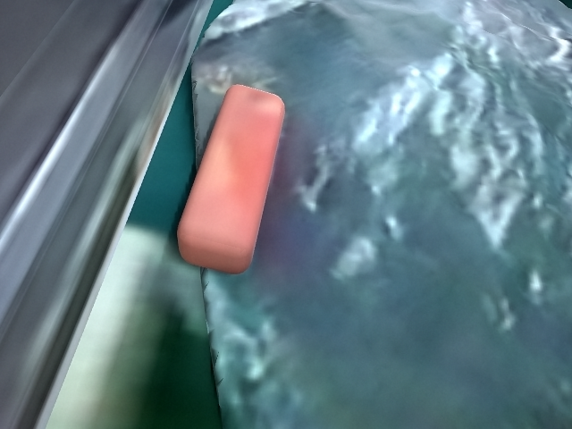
- the surface at <296, 291> depth: 7.8 in.
- point-to-point distance the surface at <296, 291>–the surface at <560, 14>: 13.4 in.
- camera-to-surface at <560, 14> distance: 14.3 in.
- the surface at <424, 104> depth: 10.3 in.
- the surface at <239, 111> distance to camera: 9.0 in.
- the surface at <393, 270> observed depth: 8.2 in.
- depth to the surface at <388, 60>: 11.1 in.
- the surface at <424, 104> / the surface at <239, 111> distance: 4.4 in.
